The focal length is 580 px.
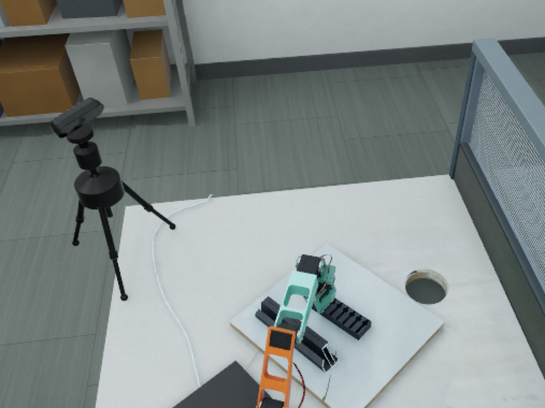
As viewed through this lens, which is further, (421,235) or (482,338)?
(421,235)

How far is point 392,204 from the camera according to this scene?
50.49 inches

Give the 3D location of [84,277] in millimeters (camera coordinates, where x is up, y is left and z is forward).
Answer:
(-271, 686, 2199)

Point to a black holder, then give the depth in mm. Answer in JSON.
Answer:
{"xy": [347, 317], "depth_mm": 1031}

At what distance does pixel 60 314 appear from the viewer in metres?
2.082

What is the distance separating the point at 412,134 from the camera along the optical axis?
8.871 feet

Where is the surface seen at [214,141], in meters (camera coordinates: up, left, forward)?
(0.292, 0.267, 2.764)

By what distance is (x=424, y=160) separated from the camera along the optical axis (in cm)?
256.0

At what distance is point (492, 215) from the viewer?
3.634 feet

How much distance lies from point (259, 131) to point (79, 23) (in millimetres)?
885

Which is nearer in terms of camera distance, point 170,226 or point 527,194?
point 527,194

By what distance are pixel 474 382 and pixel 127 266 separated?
0.703 m

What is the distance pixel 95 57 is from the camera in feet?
8.689

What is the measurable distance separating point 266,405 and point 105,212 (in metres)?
0.470

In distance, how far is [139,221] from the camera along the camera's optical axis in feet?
4.264

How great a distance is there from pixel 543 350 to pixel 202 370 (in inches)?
22.85

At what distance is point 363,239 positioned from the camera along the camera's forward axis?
1.210m

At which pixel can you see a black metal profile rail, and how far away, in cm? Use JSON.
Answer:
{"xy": [318, 350], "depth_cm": 98.4}

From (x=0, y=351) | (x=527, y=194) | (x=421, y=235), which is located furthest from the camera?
(x=0, y=351)
